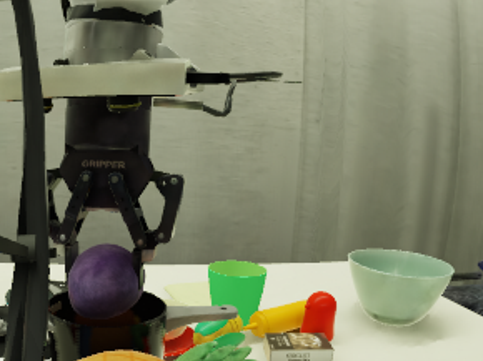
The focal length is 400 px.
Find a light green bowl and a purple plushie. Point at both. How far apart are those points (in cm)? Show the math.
Light green bowl: pixel (388, 283), depth ≈ 49.0 cm
Purple plushie: pixel (109, 295), depth ≈ 31.6 cm
Offset across the image ≈ 32.2 cm
Depth offset = 49.0 − 31.6 = 17.4 cm
Straight-line distance = √(offset across the image² + depth offset²) = √(32.2² + 17.4²) = 36.6 cm
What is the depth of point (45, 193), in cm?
9.3
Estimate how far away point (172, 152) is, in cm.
102.6
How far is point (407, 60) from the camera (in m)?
1.128
